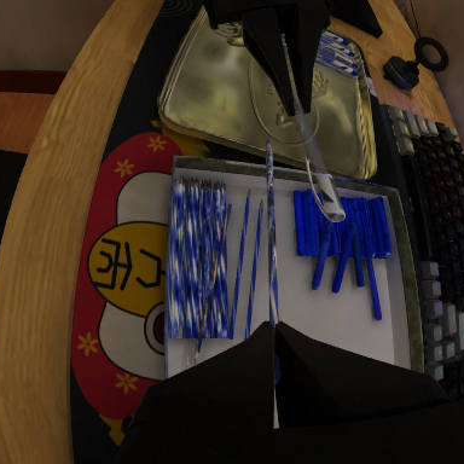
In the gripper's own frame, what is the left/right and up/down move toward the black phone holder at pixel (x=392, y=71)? 19.7 cm to the right / 21.3 cm up
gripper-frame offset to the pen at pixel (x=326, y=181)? 3.5 cm to the right / 5.4 cm up / 7.2 cm forward
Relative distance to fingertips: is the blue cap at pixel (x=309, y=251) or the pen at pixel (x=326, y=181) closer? The pen
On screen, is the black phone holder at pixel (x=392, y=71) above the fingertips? Yes
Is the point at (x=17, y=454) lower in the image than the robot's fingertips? Yes
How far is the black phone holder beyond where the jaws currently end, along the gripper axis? About 32.0 cm
